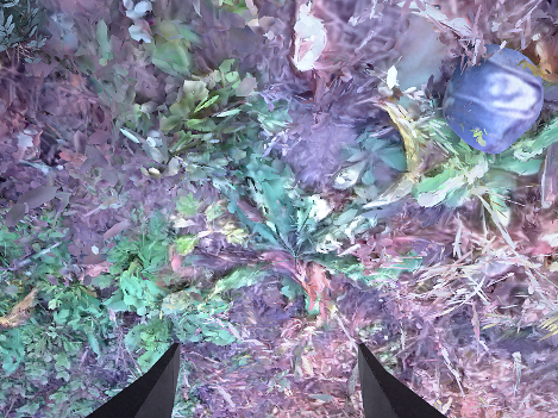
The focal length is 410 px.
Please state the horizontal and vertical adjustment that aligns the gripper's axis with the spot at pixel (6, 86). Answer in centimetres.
Left 28.3 centimetres; up 17.8 centimetres.
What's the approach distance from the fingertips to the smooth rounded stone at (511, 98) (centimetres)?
17.6 centimetres.
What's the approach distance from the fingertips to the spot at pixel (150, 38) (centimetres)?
18.4 centimetres.
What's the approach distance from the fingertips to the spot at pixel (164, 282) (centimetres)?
30.3 centimetres.
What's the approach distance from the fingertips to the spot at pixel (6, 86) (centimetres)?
24.7 centimetres.
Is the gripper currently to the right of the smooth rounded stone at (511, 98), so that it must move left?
No.
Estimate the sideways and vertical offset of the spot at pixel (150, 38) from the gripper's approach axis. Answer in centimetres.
Left 11.0 centimetres; up 21.0 centimetres.
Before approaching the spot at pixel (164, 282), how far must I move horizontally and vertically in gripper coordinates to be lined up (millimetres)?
Left 135 millimetres; down 53 millimetres.
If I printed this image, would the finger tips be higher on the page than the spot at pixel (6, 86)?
No.
